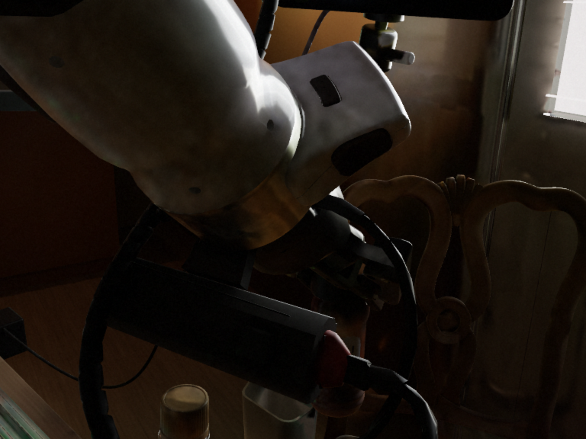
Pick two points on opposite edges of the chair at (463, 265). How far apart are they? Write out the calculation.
True size ≈ 45.4 cm
Opposite edges: (438, 419), (477, 182)
Size in pixels = √((477 - 438)² + (419 - 182)²) = 240 px
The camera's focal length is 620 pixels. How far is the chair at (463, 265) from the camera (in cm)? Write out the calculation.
Depth = focal length × true size / size in pixels = 620 × 45.4 / 240 = 117.3 cm
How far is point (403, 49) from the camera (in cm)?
166.5
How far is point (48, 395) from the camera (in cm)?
199.9
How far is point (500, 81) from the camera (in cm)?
140.7
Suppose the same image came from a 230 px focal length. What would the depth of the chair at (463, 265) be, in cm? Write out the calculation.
Depth = focal length × true size / size in pixels = 230 × 45.4 / 240 = 43.5 cm
